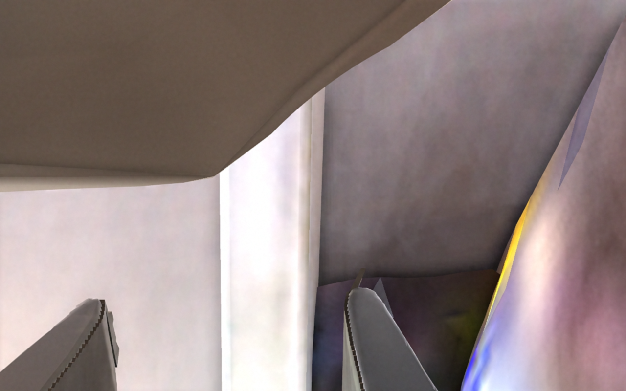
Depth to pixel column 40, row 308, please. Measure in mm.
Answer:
168 millimeters
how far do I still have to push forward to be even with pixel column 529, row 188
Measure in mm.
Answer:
48 millimeters
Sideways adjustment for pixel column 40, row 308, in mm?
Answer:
left: 49 millimeters
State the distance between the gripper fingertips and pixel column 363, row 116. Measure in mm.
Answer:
62 millimeters
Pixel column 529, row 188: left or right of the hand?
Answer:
right
